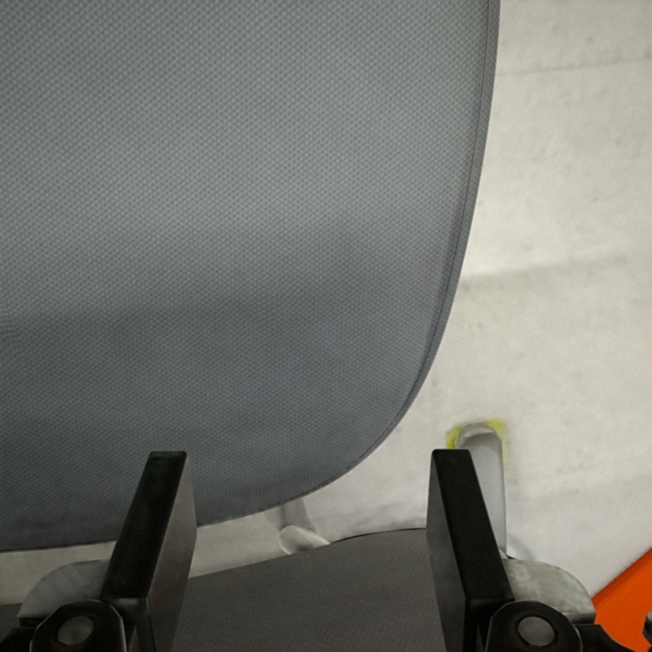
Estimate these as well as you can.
- approach-axis distance from the jaw tips to the point at (278, 247): 22.6 cm
- sideways alignment to the point at (9, 144): 13.8 cm to the left
- the point at (54, 243) observed depth: 34.6 cm
- the point at (54, 243) lateral side vs the fingertips: left
- the point at (9, 144) approach depth from the gripper tips: 21.1 cm
